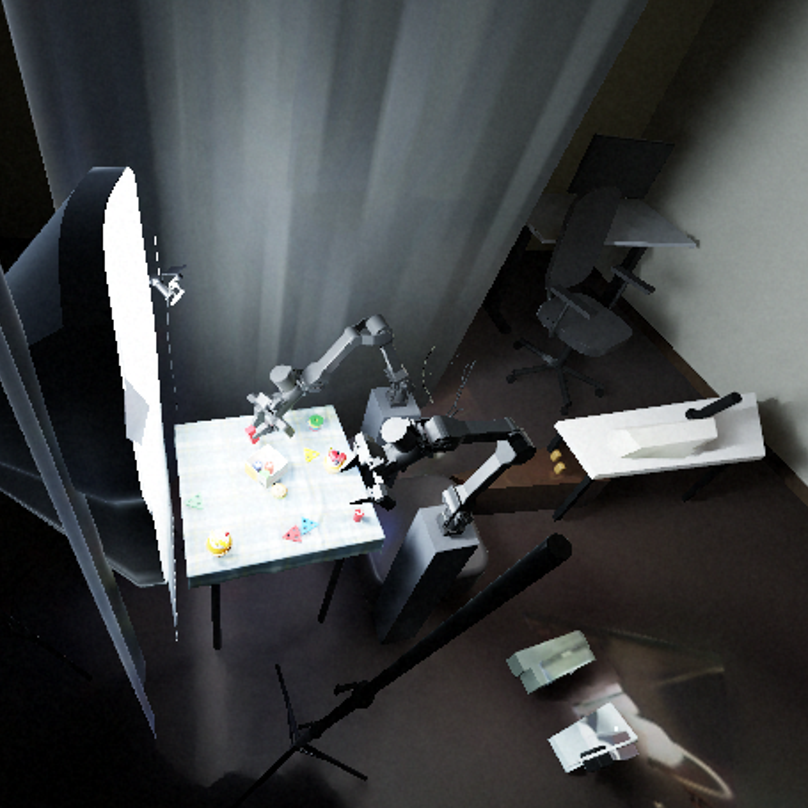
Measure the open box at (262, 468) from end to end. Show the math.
True span ≈ 10.6 cm
Edge pixels: (253, 479), (278, 453)
Span in the image = sqrt((278 - 253)^2 + (479 - 453)^2) = 36 px
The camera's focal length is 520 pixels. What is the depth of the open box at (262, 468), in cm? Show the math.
Distance from the camera = focal length * true span / span in the image = 520 * 10.6 / 36 = 153.1 cm
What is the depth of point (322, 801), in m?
1.61
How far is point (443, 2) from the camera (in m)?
1.29
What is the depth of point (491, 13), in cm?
131.3
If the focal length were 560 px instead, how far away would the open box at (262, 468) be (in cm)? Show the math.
Distance from the camera = focal length * true span / span in the image = 560 * 10.6 / 36 = 164.9 cm
